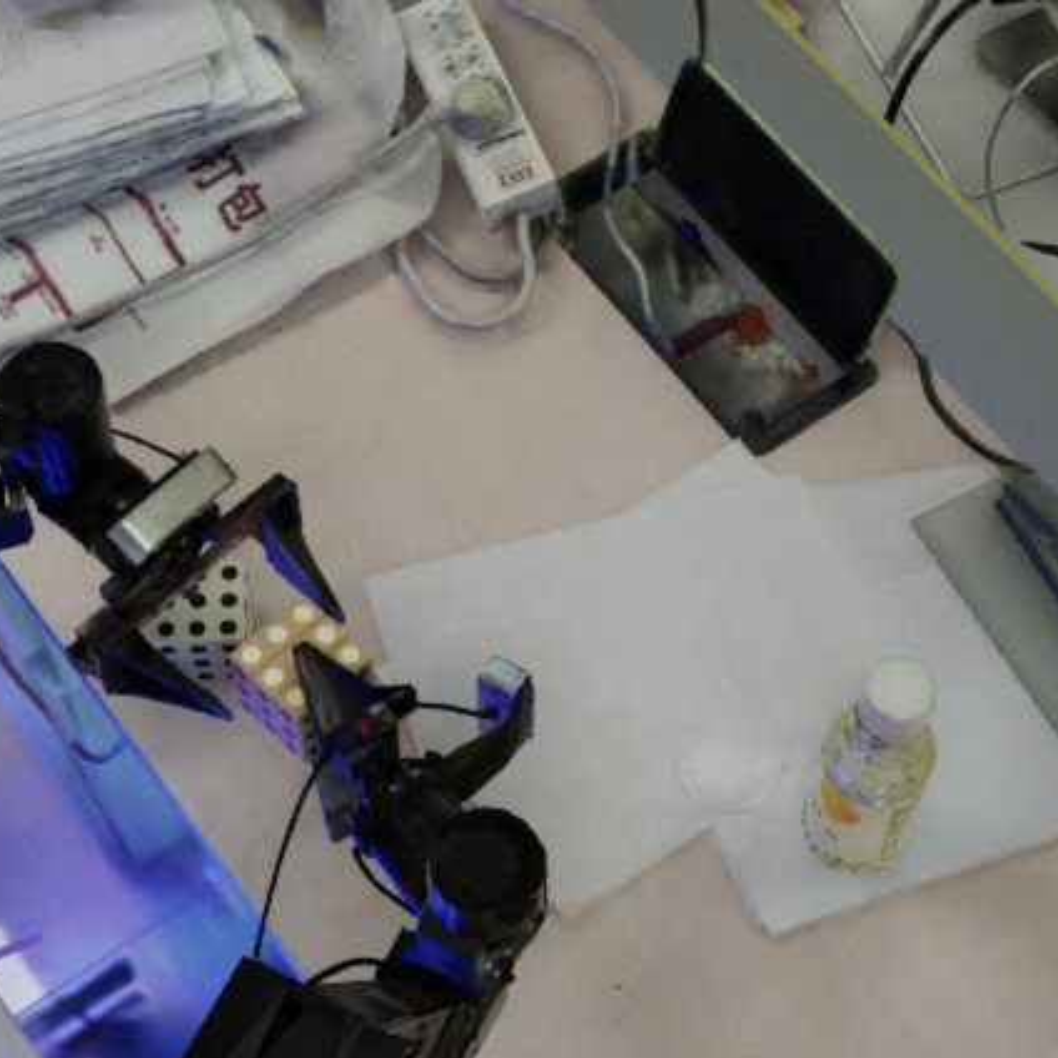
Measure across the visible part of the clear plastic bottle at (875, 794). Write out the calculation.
Physical size ≈ 6.1 cm
Endpoints: (816, 776), (917, 807)
Apparent size = √((917 − 816)² + (807 − 776)²) = 106 px
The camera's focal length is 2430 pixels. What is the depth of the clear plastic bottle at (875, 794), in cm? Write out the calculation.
Depth = focal length × physical size ÷ apparent size = 2430 × 6.1 ÷ 106 = 139.8 cm
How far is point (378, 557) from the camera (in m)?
1.605
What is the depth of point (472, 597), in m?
1.588
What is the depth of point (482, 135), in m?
1.683
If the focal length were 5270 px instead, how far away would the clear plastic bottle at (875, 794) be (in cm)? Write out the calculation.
Depth = focal length × physical size ÷ apparent size = 5270 × 6.1 ÷ 106 = 303.3 cm
